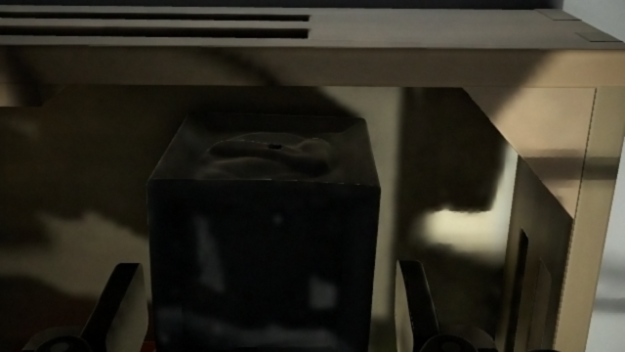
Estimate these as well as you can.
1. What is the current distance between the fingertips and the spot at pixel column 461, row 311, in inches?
around 2.8 inches
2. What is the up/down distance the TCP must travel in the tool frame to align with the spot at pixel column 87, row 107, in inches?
up 1.8 inches
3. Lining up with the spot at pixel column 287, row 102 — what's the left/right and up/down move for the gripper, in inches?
right 0.2 inches, then up 1.8 inches
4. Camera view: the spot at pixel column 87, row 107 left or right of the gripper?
left
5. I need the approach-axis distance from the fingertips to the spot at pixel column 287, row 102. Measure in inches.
around 1.0 inches
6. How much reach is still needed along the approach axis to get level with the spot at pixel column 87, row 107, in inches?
around 0.9 inches
